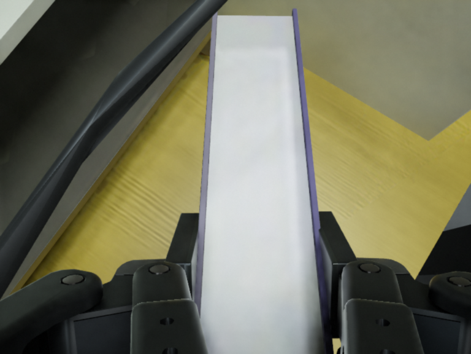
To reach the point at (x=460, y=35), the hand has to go right.
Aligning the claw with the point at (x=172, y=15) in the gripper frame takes 0.070 meters to the left and 0.090 meters up.
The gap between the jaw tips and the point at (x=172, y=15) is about 0.380 meters.
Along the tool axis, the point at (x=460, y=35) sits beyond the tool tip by 0.176 meters.
